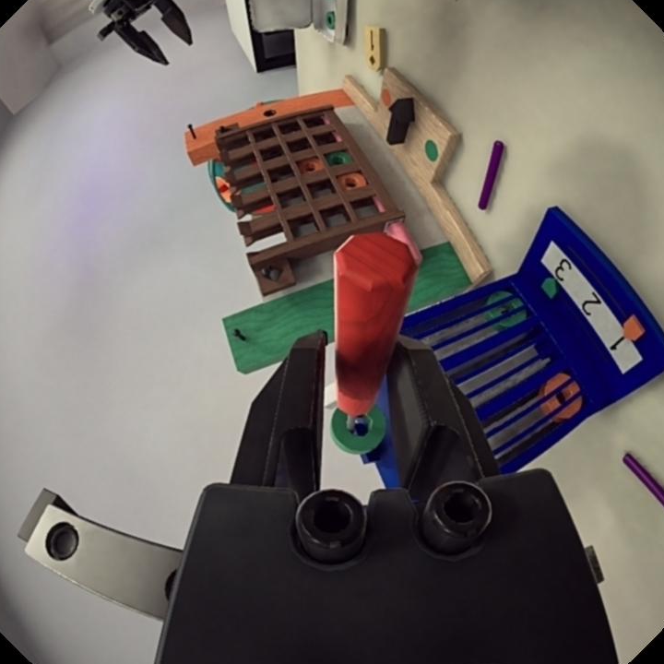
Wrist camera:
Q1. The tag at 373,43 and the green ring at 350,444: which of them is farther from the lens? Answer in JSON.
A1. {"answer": "tag"}

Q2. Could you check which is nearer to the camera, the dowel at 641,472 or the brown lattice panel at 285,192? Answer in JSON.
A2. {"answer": "dowel"}

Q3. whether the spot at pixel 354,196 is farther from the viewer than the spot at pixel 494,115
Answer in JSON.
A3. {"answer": true}

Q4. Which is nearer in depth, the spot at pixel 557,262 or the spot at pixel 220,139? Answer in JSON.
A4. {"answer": "spot at pixel 557,262"}

